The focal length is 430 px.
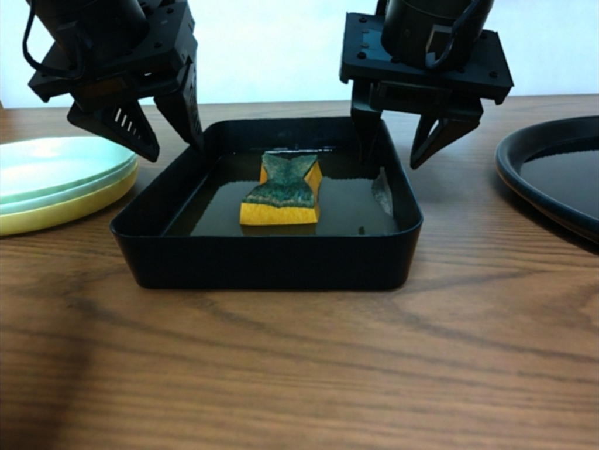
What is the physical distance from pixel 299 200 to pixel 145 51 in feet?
0.46

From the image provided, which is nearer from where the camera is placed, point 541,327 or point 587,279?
point 541,327

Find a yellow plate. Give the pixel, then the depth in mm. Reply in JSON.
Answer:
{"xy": [69, 212], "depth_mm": 347}

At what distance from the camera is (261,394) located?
0.632 feet

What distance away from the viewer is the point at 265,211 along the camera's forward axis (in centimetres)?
31.7

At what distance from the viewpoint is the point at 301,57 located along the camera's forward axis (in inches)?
28.69

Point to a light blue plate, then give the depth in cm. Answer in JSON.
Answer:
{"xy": [127, 167], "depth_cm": 38.8}

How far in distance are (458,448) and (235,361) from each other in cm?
10.5

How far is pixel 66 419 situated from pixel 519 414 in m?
0.19

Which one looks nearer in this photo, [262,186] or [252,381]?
[252,381]

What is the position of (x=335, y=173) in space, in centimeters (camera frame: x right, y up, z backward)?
(3.4, 4.9, -41.0)

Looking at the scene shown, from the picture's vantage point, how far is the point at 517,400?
18.3 centimetres

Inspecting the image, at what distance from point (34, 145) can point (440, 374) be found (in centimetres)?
47.2

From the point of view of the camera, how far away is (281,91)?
0.76 metres

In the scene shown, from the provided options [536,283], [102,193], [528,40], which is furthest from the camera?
[528,40]

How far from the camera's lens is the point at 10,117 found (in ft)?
2.50

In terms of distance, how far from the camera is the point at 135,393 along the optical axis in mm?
196

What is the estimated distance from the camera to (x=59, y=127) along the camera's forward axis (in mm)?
675

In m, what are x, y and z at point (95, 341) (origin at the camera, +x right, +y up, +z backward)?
(-0.109, -0.062, -0.229)
